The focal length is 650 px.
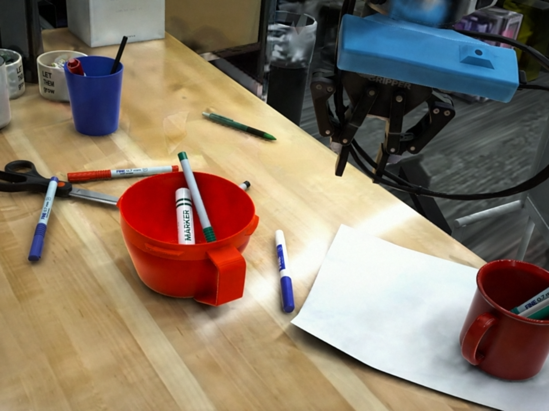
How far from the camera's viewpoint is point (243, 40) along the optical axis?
209.0cm

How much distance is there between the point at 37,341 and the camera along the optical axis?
598 millimetres

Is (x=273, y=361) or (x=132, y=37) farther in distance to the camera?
(x=132, y=37)

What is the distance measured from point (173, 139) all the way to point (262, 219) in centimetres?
23.5

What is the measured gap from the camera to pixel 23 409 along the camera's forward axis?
1.752 ft

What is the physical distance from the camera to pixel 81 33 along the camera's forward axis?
1256mm

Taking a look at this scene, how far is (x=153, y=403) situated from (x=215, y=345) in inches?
3.41

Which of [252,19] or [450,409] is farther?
[252,19]

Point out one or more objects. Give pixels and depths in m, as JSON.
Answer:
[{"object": "scissors", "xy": [31, 184], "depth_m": 0.792}, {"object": "marker", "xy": [284, 260], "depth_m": 0.718}, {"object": "blue cup", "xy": [85, 92], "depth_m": 0.896}]

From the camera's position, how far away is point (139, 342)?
0.610m

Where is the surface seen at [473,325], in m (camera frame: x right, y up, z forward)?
(0.176, -0.107, 0.579)

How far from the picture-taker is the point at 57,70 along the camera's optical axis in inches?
39.25

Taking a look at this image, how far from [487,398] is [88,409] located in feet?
1.146

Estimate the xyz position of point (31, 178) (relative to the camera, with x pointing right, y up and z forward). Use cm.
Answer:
(-29.6, 3.3, 79.9)

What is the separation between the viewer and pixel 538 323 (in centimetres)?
56.5

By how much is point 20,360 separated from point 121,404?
0.105m

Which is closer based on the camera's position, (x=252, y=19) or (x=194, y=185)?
(x=194, y=185)

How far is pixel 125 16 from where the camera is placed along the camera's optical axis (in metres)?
1.248
